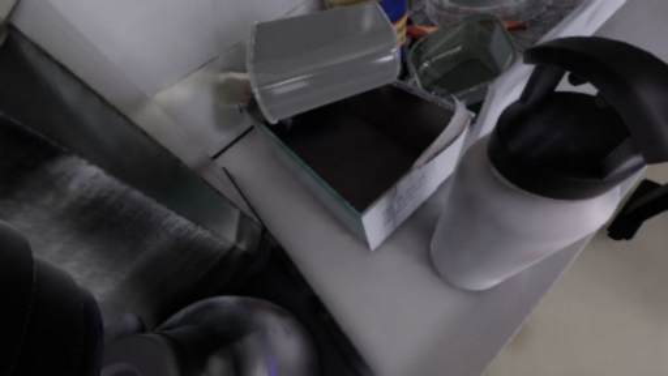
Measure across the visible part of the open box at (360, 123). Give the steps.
True size: about 20.9 cm
Opposite edges: (302, 181), (398, 86)
Size in the image = sqrt((398 - 302)^2 + (181 - 86)^2) = 135 px
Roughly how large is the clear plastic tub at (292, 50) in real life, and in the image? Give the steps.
True size: about 19.4 cm
Opposite edges: (249, 77), (393, 26)
Size in the image = sqrt((393 - 249)^2 + (77 - 26)^2) = 153 px
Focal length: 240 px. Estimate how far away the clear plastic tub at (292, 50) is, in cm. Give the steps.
Depth = focal length * true size / size in the image = 240 * 19.4 / 153 = 30.4 cm
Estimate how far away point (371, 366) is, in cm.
28.1
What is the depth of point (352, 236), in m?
0.37
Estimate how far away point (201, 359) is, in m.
0.17
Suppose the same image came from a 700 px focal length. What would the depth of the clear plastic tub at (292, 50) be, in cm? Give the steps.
Depth = focal length * true size / size in the image = 700 * 19.4 / 153 = 88.8 cm
